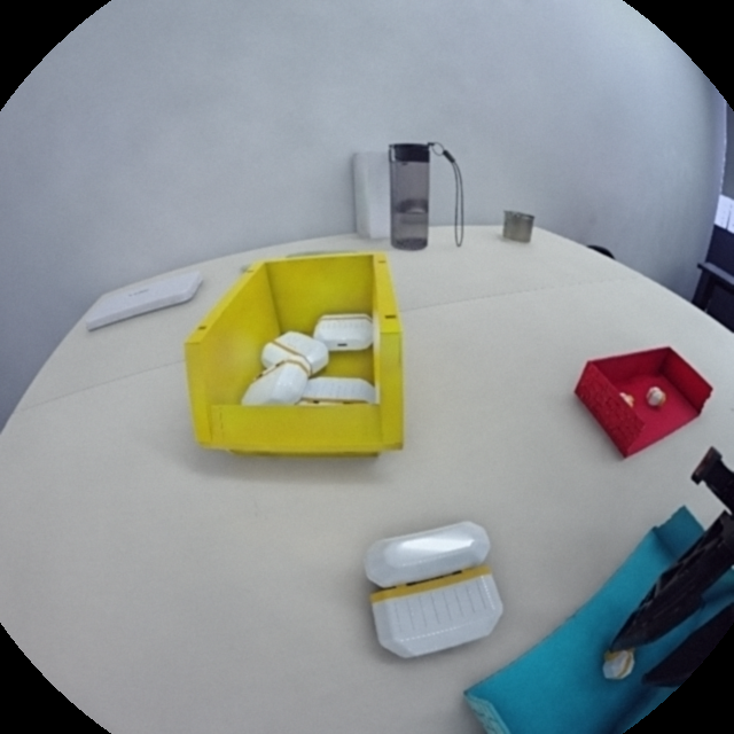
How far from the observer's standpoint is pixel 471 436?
0.192 metres

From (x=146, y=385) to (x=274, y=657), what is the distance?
0.258 m

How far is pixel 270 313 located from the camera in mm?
269

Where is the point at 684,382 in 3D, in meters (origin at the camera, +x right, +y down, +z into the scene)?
(0.320, 0.016, 0.192)

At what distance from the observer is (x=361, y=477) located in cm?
17.2

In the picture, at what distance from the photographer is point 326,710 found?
2.74 inches

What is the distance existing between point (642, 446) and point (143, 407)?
41.0 cm

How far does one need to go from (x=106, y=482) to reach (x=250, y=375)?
0.473 feet

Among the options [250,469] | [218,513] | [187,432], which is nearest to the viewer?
[218,513]

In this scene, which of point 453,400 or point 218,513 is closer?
point 218,513

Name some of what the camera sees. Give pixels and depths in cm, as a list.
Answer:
- white box (158, 293): 39.0 cm
- grey water bottle (411, 228): 49.2 cm
- open white earbud case (411, 560): 10.0 cm
- silver metal cup (517, 221): 56.5 cm
- red tray (596, 374): 18.7 cm

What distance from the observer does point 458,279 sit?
1.343 ft

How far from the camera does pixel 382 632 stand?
9.0 centimetres

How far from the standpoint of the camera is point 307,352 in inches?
9.08

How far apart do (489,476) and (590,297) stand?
375 mm

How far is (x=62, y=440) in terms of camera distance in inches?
7.19

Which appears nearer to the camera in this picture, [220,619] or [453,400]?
[220,619]

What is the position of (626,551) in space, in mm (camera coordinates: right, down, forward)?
(149, 106, 109)
